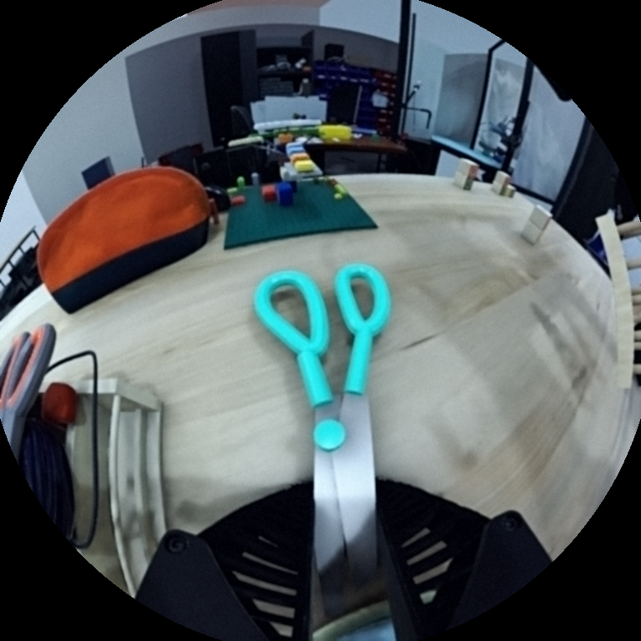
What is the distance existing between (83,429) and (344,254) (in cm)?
23.7

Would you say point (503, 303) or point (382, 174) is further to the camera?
point (382, 174)

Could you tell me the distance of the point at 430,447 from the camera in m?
0.105

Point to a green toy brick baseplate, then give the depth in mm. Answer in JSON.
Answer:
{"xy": [289, 219], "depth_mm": 229}

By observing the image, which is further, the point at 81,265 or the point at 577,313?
the point at 577,313

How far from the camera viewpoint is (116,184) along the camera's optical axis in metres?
0.127

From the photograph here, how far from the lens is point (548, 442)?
9.2 cm

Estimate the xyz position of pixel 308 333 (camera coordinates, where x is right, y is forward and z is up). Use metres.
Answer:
(-0.008, 0.150, -0.008)

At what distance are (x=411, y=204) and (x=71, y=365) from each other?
0.442m

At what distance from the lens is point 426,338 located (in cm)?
14.8

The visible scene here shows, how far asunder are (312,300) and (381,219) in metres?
0.170

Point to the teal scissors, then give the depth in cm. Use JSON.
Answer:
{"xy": [350, 448], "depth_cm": 8.7}

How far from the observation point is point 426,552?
0.067 meters

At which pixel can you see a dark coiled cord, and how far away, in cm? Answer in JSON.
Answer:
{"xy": [94, 440], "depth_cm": 5.2}

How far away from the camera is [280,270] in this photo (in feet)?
0.611

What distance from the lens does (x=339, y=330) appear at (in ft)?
0.495

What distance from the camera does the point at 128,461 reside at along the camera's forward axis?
0.085m

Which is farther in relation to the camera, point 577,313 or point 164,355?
point 577,313

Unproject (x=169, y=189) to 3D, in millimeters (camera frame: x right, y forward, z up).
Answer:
(-138, 156, 119)

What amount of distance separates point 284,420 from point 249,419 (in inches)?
0.78
